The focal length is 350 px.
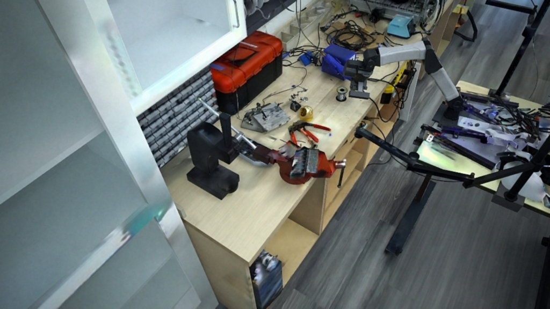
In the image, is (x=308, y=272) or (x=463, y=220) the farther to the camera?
(x=463, y=220)

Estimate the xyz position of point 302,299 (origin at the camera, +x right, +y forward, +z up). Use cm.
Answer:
(16.2, 207.4, -85.3)

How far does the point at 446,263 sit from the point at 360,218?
1.905ft

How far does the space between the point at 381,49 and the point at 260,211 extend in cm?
84.0

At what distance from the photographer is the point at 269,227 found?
4.420 ft

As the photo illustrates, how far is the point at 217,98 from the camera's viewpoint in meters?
1.736

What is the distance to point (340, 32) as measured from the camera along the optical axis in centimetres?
219.4

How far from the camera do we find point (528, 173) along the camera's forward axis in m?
1.284

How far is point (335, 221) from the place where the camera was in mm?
2413

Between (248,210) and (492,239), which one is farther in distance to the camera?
(492,239)

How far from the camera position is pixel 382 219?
7.910 ft

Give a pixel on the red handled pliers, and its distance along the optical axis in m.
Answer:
(298, 124), 1.703 m

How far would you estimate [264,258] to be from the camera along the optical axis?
1.674 m

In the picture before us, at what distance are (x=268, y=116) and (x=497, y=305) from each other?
1.693 meters

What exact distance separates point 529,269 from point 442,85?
141.1cm

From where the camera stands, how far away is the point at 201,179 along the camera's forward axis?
1.456 meters

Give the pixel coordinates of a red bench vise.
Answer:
(292, 163)

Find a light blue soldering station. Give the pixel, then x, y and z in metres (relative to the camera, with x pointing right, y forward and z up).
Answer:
[404,32], at (0.788, 2.155, 0.746)

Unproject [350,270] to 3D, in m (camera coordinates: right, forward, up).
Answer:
(0.466, 2.180, -0.718)
